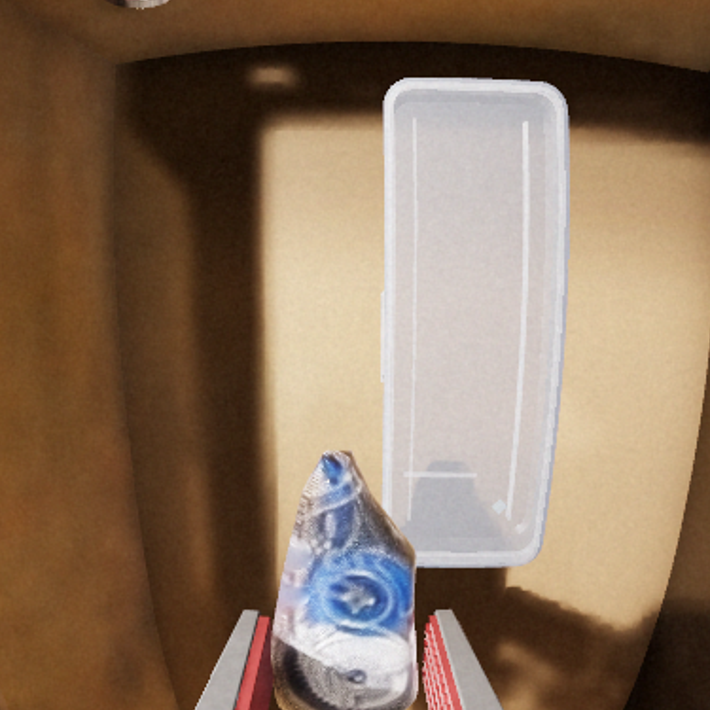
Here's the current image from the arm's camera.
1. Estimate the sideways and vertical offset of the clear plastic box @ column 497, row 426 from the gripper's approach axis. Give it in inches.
right 1.6, up 2.4
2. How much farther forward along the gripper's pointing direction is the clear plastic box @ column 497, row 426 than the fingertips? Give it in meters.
0.013
